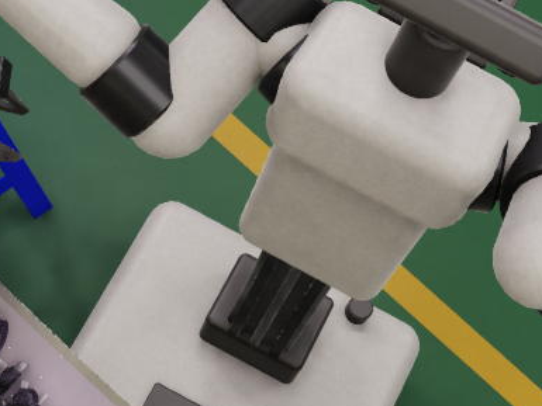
lens-to-surface at column 186, row 405 distance	2.24 m
which nearer the surface at column 223, row 151 or the surface at column 173, row 65	the surface at column 173, row 65
camera-to-surface at column 171, row 188 distance	2.59 m
the surface at column 318, row 384 distance to camera	2.30 m
dist the surface at column 369, row 392 to the surface at column 96, row 292	0.49 m
the surface at column 96, row 292 depth estimate	2.49 m
the surface at column 369, row 392 range from camera	2.31 m
